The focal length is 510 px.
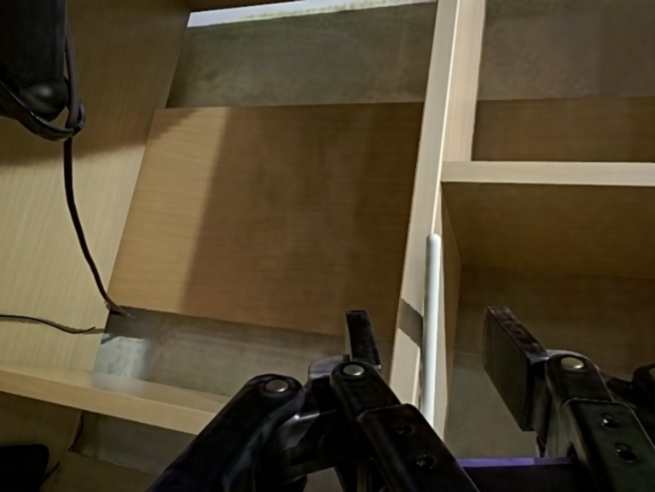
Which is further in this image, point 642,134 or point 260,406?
point 642,134

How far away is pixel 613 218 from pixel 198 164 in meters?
0.53

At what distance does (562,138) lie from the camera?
1.869ft

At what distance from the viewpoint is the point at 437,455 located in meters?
0.09

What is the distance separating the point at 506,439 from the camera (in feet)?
1.81

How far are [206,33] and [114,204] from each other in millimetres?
359

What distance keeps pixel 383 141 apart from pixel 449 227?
23.9 cm

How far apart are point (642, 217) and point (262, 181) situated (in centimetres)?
44.8

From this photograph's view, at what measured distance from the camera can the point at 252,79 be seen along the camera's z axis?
810 mm

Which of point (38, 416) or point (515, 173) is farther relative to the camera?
point (38, 416)

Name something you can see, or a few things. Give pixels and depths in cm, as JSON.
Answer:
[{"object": "white stylus", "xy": [426, 396], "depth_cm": 32.8}]

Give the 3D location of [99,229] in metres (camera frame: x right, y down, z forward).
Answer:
(-0.308, -0.022, 0.683)

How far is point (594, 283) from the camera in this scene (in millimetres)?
518

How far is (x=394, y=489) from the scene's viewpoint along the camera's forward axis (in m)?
0.08

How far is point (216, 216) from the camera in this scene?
0.68 meters

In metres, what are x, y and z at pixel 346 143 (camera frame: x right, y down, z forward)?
(0.025, -0.131, 0.653)

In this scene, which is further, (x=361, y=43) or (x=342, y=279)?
(x=361, y=43)

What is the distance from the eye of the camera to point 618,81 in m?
0.63
